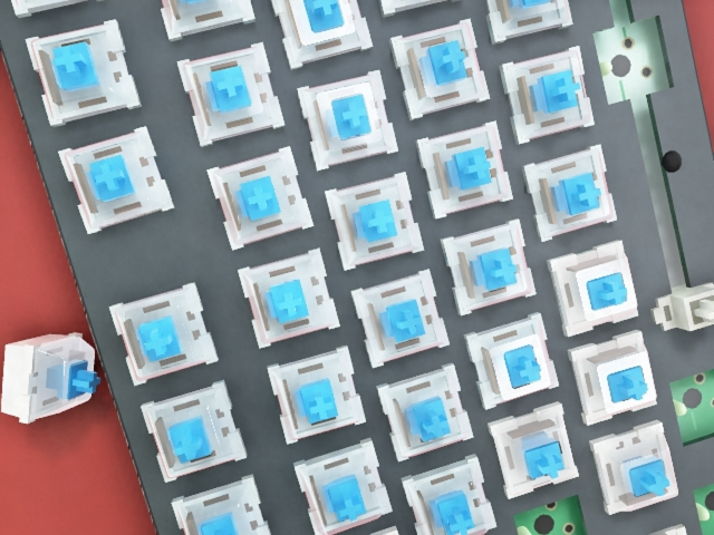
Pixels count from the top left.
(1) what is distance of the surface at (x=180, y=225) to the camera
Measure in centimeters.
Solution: 12.1 cm
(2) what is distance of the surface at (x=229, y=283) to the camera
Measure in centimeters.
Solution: 12.3 cm
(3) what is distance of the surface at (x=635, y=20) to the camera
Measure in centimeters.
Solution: 12.9 cm
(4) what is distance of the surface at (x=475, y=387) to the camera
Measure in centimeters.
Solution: 13.1 cm
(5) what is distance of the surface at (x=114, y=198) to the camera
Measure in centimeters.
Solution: 11.4 cm
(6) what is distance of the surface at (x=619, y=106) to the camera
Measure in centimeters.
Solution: 13.0 cm
